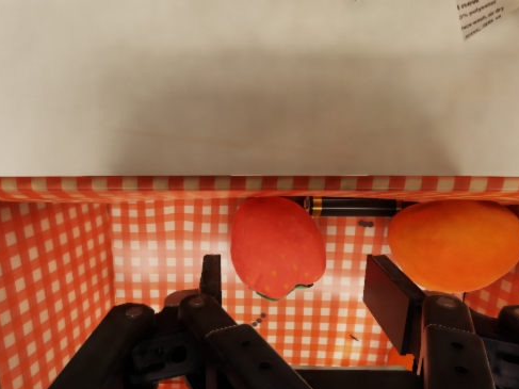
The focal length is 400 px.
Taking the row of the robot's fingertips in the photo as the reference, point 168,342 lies below it.
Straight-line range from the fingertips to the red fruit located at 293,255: 23 millimetres.
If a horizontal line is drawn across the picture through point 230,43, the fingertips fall below it.
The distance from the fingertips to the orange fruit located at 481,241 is 86 millimetres.
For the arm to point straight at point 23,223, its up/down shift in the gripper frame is 18 millimetres up.
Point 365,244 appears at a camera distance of 233 millimetres.
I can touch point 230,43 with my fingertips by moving 25 millimetres to the left, 98 millimetres up and 77 millimetres forward.
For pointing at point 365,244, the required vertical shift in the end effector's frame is down.
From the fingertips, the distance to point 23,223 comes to 117 millimetres.
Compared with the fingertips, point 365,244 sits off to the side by 55 millimetres to the right.
